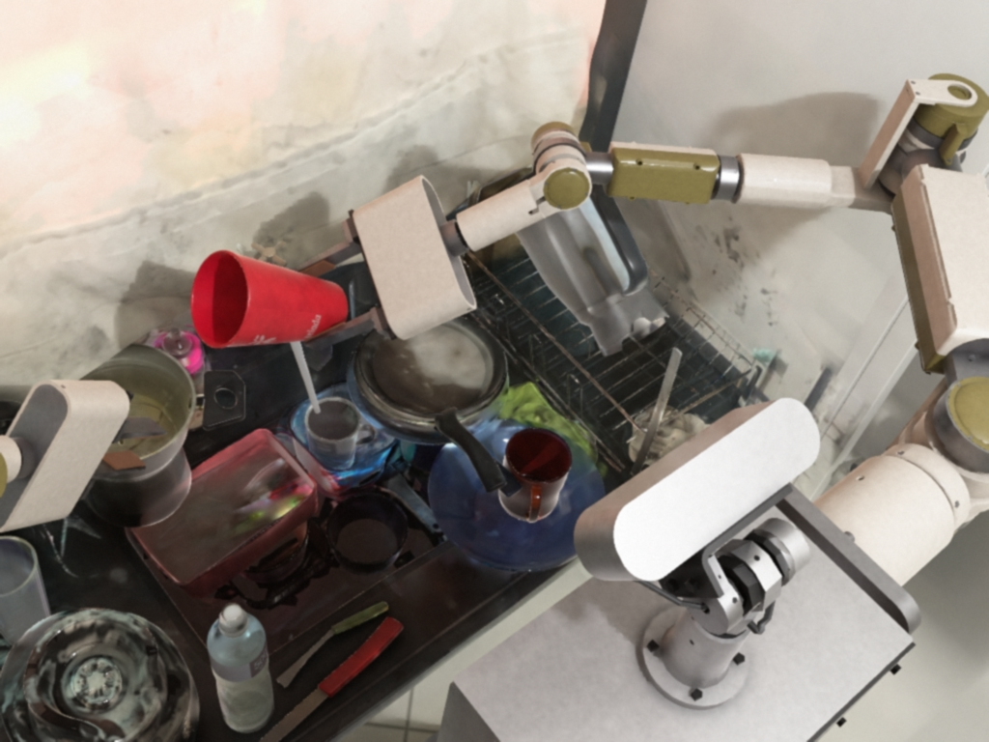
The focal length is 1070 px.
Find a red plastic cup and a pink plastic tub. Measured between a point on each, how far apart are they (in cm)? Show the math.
Red plastic cup: pixel (235, 296), depth ≈ 110.4 cm
Pink plastic tub: pixel (220, 547), depth ≈ 139.4 cm
Difference across the image ≈ 32.0 cm
Depth difference = 139.4 - 110.4 = 29.0 cm
Distance = √(difference across the image² + depth difference²) = √(32.0² + 29.0²) = 43.2 cm
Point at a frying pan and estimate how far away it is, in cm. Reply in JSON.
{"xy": [442, 356], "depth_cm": 150.8}
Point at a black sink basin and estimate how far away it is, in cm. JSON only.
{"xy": [121, 538], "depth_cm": 137.6}
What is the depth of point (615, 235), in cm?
144.1
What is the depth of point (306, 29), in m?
1.218
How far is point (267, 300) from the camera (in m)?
1.032
